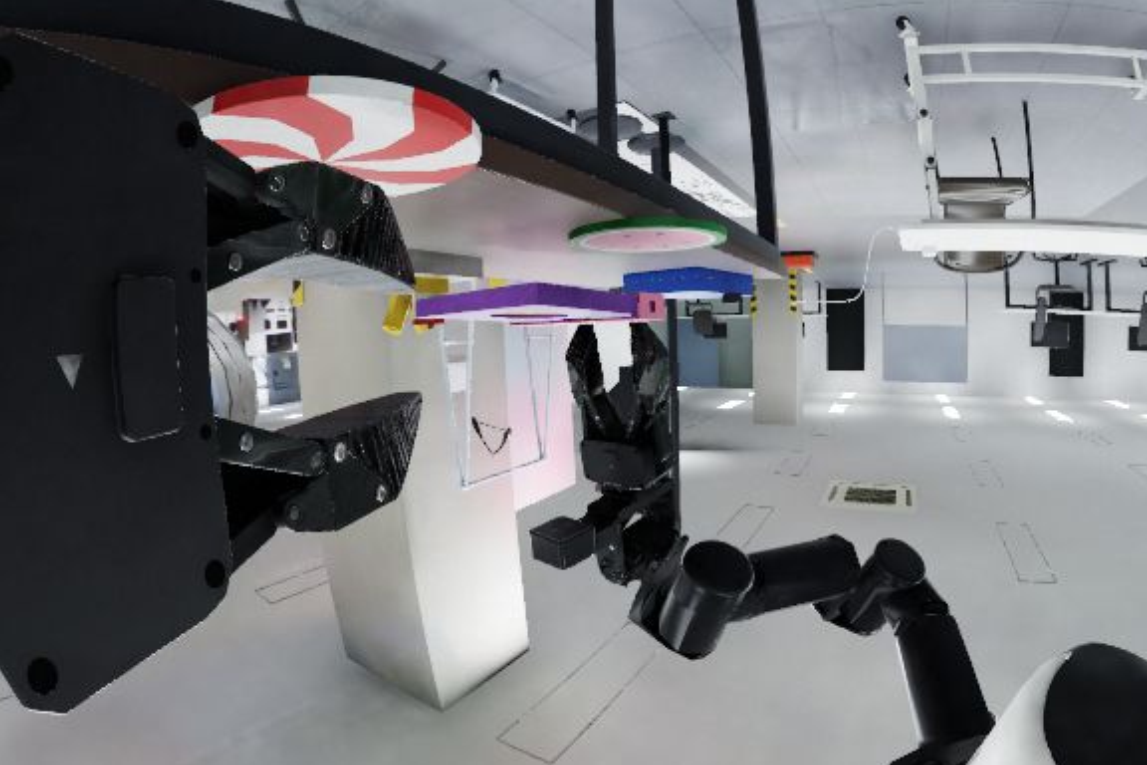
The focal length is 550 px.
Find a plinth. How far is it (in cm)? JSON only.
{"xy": [445, 267], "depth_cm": 48.7}
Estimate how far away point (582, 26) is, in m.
1.45
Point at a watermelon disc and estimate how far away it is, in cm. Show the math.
Location: (648, 240)
Endpoints: (568, 235), (726, 235)
Apparent size = 726 - 568 = 158 px
Physical size ≈ 12.7 cm
Distance = focal length · physical size / apparent size = 550 · 12.7 / 158 = 44.2 cm
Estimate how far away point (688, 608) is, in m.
0.52
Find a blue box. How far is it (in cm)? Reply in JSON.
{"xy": [719, 285], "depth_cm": 73.7}
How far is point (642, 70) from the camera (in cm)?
178.5
